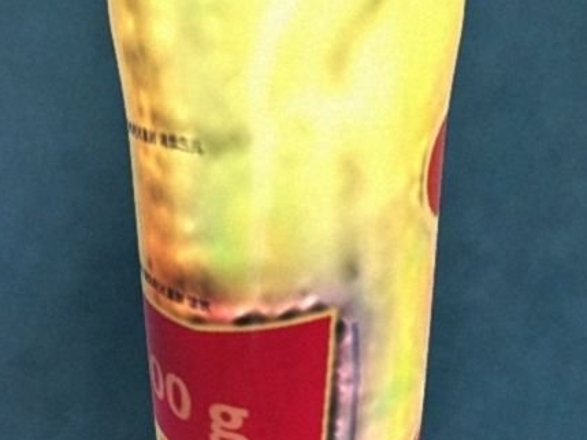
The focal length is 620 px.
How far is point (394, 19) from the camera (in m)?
0.087
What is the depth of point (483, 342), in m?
0.188
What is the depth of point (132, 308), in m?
0.159
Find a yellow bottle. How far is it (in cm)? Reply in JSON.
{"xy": [357, 0], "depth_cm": 8.4}
